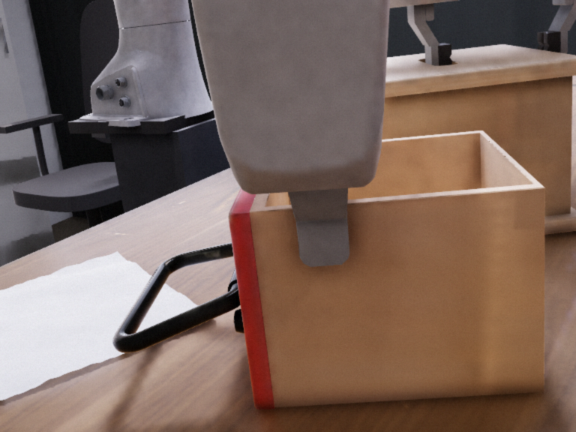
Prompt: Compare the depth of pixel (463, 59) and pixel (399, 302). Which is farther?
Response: Looks like pixel (463, 59).

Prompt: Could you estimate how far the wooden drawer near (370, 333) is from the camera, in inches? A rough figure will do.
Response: It's 11 inches away.

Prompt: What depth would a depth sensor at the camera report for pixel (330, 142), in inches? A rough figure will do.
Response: Depth: 6 inches.

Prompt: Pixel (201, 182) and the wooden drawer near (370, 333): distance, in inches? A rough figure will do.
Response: They're about 17 inches apart.

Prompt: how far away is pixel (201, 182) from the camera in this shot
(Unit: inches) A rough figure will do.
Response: Approximately 27 inches.

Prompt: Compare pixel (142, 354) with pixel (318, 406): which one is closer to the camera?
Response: Pixel (318, 406) is nearer the lens.

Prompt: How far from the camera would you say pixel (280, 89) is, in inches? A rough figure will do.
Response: Its depth is about 6 inches.

